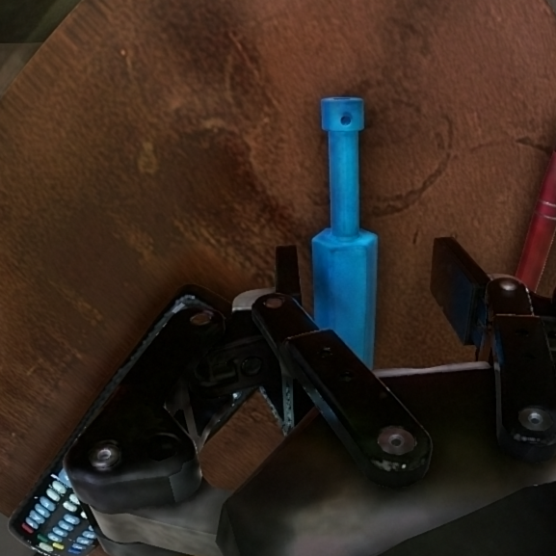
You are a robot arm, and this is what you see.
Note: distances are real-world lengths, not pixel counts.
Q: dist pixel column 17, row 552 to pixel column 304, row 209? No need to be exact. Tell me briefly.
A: About 0.46 meters apart.
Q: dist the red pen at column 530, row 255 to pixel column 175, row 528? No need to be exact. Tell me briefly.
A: About 0.17 meters apart.
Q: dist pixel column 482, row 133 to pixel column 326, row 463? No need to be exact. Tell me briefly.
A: About 0.14 meters apart.
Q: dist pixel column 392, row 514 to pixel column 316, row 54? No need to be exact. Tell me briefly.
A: About 0.14 meters apart.
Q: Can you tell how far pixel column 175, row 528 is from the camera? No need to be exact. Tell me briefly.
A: Roughly 0.08 meters.
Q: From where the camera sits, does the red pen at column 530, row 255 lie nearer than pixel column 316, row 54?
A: no
